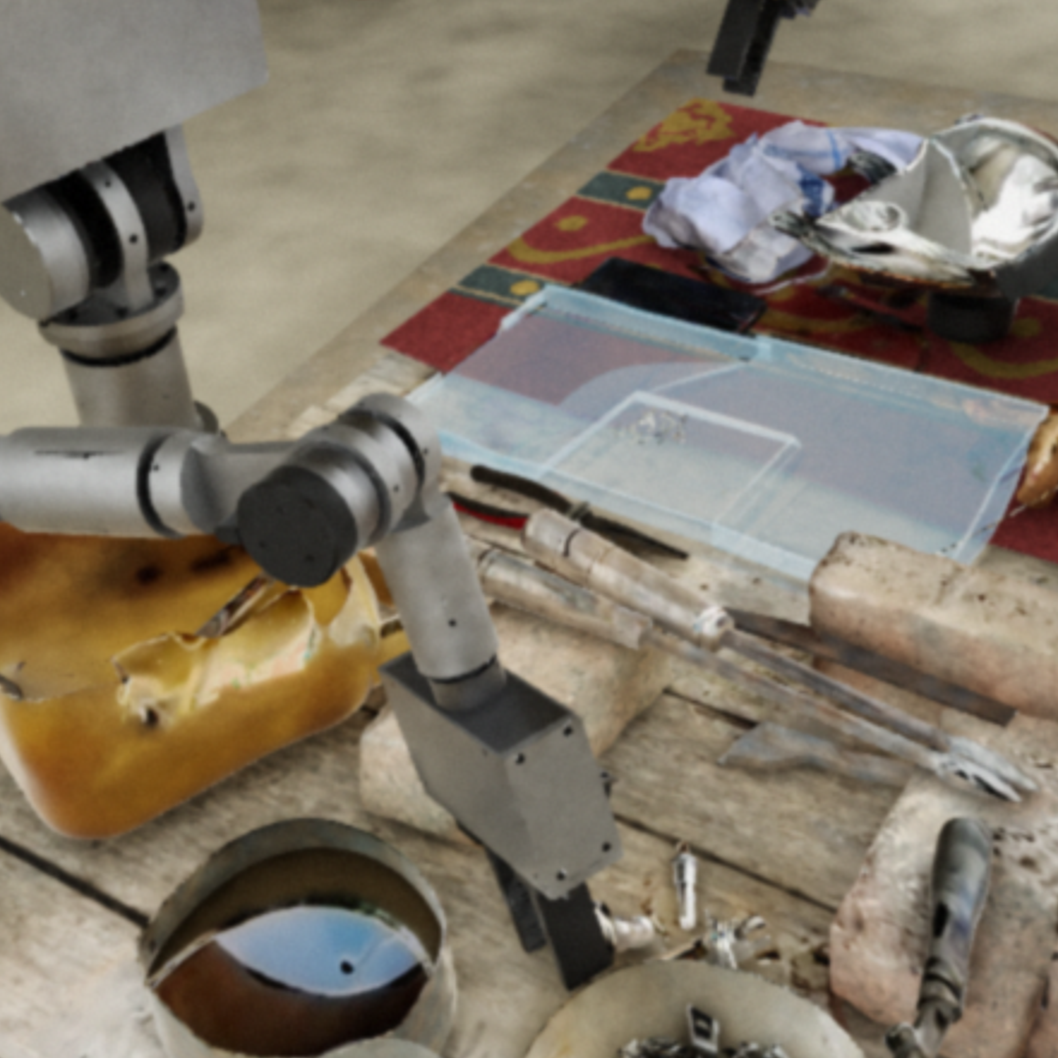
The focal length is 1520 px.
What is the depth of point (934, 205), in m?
1.346
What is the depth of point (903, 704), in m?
0.968
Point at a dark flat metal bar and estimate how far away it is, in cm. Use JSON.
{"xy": [826, 646], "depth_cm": 94.3}
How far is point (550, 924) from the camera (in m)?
0.784
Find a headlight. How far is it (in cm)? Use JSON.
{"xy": [963, 212], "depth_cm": 134.7}
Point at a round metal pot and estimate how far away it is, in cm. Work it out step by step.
Location: (310, 960)
Opposite edges: (165, 1051), (431, 888)
Apparent size = sqrt((431 - 165)^2 + (1051 - 888)^2) = 312 px
True size ≈ 16.2 cm
Depth = focal length * true size / apparent size = 1520 * 16.2 / 312 = 78.9 cm
